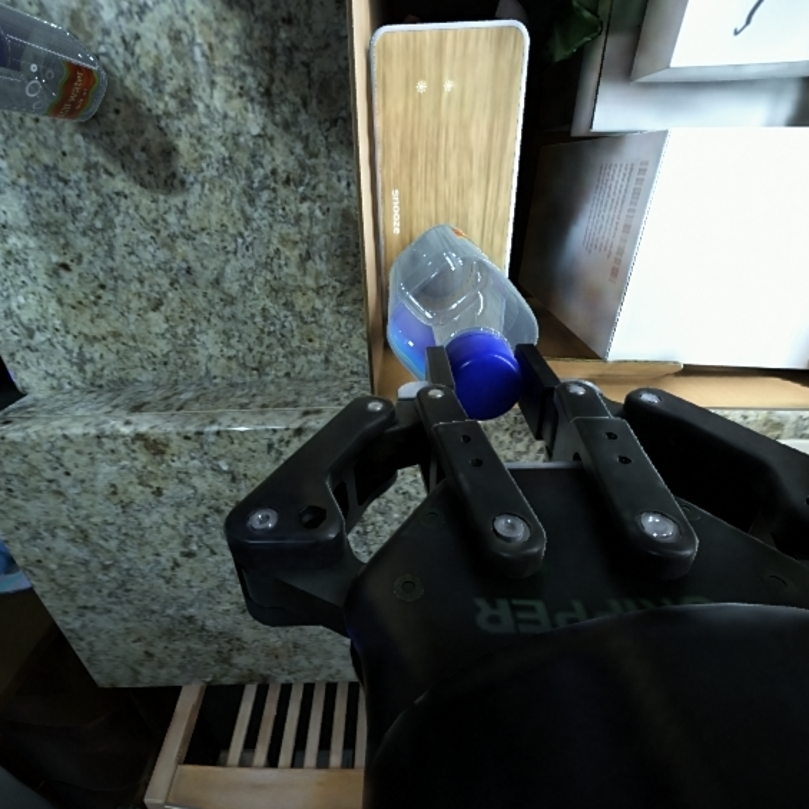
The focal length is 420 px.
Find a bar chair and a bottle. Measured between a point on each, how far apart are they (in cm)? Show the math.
Bar chair: at (245, 803), depth ≈ 68.9 cm
Bottle: at (436, 291), depth ≈ 18.4 cm
Difference across the image ≈ 78.4 cm
Depth difference = 68.9 - 18.4 = 50.5 cm
Total distance = sqrt(difference across the image^2 + depth difference^2) = sqrt(78.4^2 + 50.5^2) = 93.3 cm
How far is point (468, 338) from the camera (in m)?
0.161
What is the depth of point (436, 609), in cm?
6.7
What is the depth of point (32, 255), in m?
0.474
